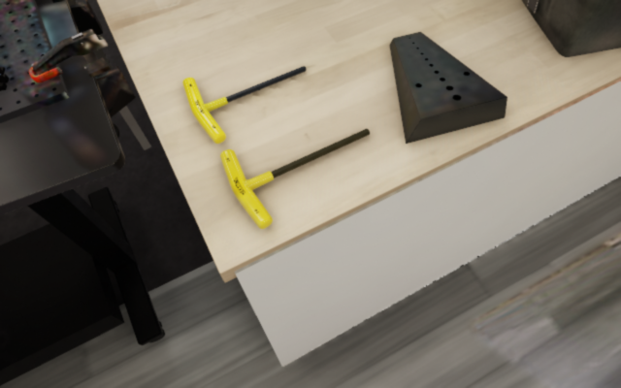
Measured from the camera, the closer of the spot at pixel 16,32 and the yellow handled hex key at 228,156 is the yellow handled hex key at 228,156.
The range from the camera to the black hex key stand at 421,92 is 62.2 centimetres.
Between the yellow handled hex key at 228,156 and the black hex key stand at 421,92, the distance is 28.6 centimetres.
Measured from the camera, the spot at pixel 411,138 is 61.9 centimetres away.
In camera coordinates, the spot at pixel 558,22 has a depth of 68.6 centimetres.
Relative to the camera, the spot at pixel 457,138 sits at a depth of 63.1 centimetres.
